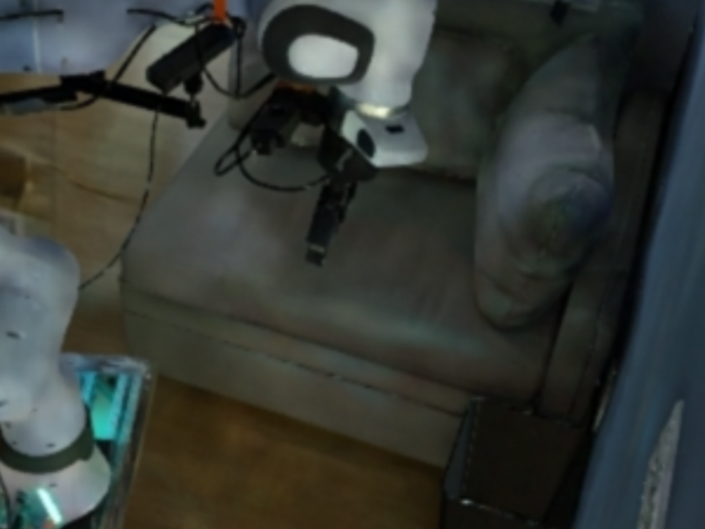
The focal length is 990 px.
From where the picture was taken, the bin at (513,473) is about 222 cm away.
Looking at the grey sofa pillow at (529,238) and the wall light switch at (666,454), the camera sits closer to the wall light switch.
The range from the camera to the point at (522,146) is 223 cm.
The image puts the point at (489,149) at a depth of 231 cm.
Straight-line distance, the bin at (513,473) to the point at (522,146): 73 cm.
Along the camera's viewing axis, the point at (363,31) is 97 cm out.
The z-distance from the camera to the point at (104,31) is 93 cm.
